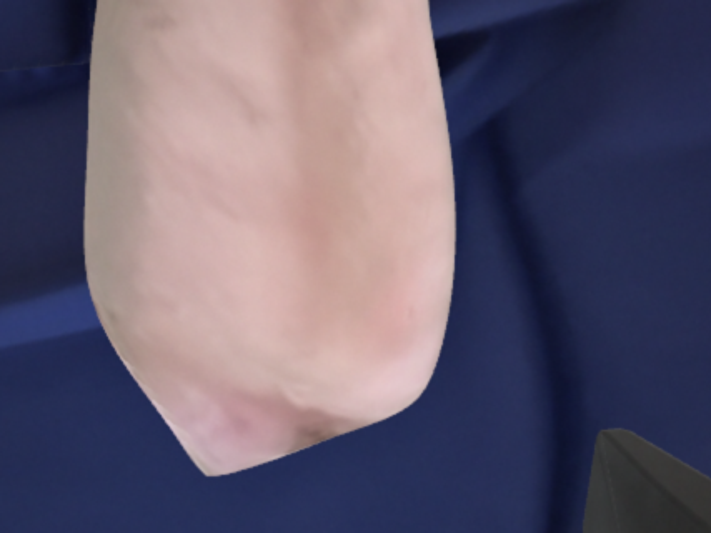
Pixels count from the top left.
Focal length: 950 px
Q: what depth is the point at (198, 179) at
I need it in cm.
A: 13.3 centimetres.
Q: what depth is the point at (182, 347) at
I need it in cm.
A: 13.2 centimetres.
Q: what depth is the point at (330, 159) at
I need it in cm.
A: 12.9 centimetres.
